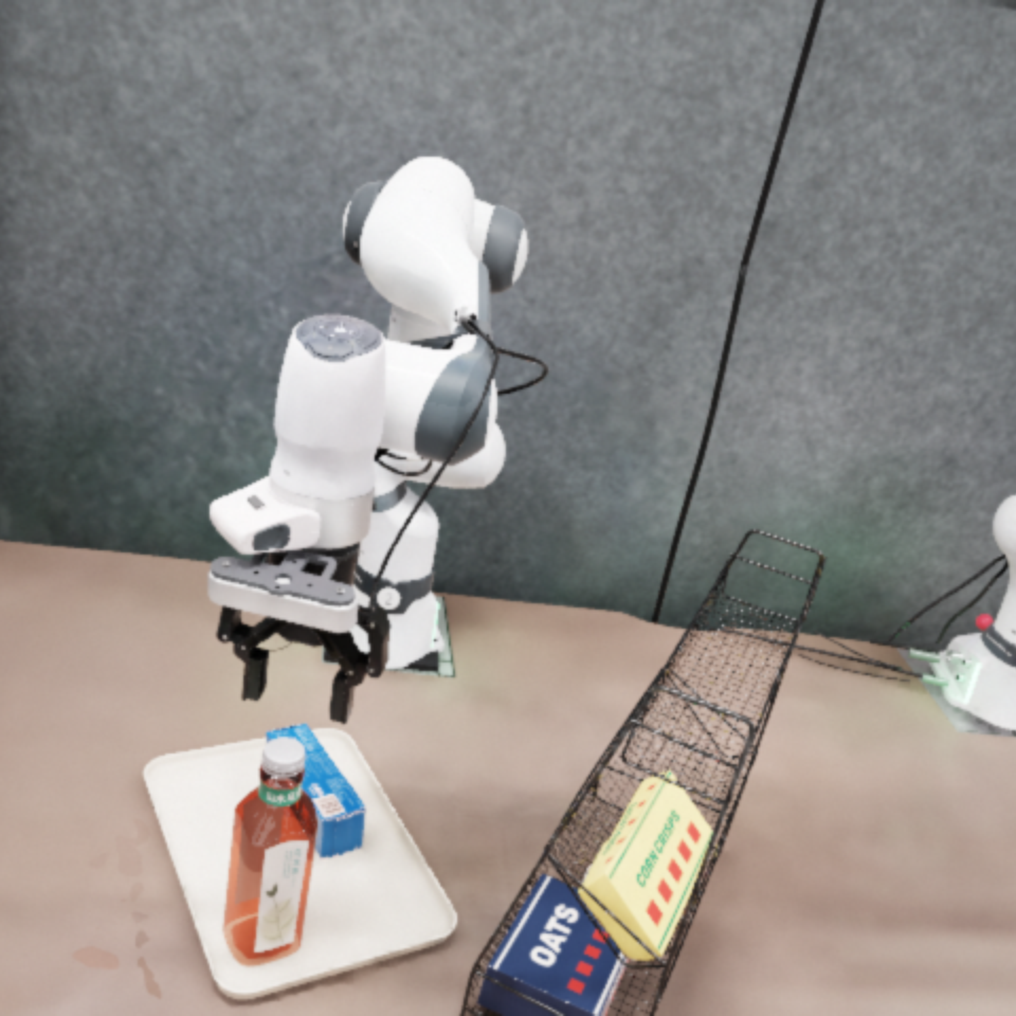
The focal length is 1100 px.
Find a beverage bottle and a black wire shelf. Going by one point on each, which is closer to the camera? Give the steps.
Beverage bottle: pixel (252, 921), depth ≈ 107.6 cm
Black wire shelf: pixel (636, 722), depth ≈ 91.4 cm
Compare the depths: 91.4 < 107.6
Closer to the camera: black wire shelf
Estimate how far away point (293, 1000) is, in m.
1.082
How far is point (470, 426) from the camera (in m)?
0.946
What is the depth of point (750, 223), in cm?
170.1
